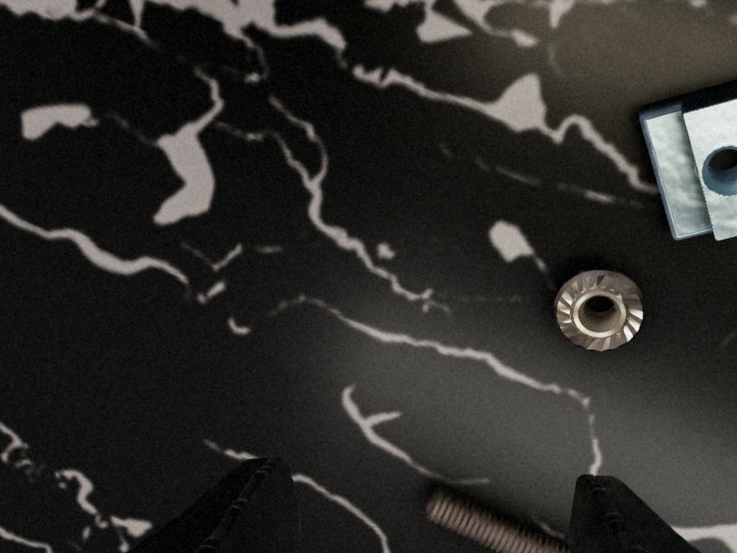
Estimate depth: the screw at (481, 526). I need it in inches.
8.7 inches

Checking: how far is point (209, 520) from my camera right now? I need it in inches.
4.8 inches

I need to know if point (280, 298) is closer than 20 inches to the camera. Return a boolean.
True

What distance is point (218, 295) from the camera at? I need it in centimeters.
21.6 centimeters

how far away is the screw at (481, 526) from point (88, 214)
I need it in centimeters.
7.9 centimeters

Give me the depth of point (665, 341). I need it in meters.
0.208 meters

